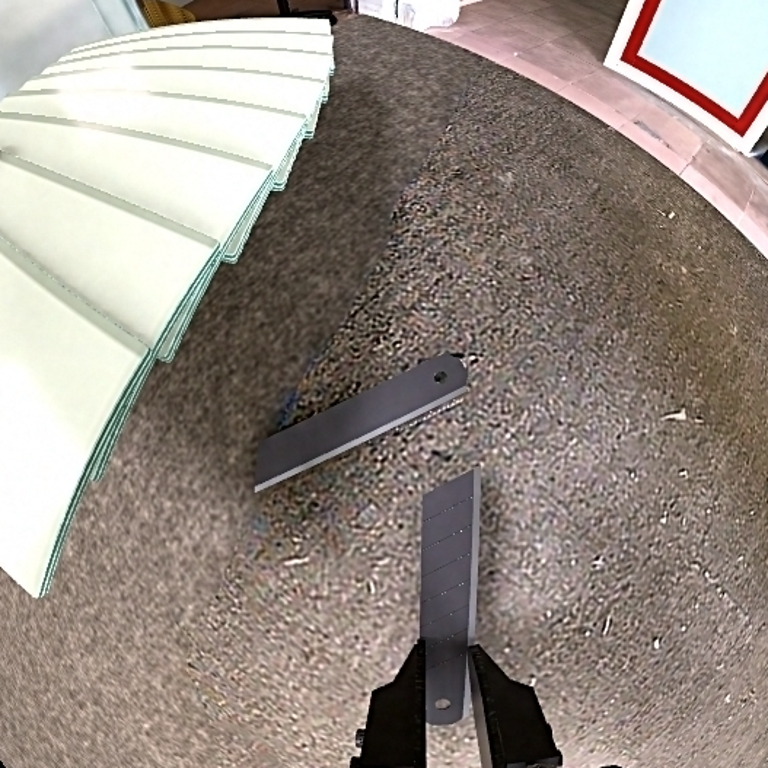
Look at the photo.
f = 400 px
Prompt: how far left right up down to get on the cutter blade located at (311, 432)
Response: 2.0 inches left / 2.8 inches up

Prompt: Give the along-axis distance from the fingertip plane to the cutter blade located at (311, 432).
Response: 1.4 inches

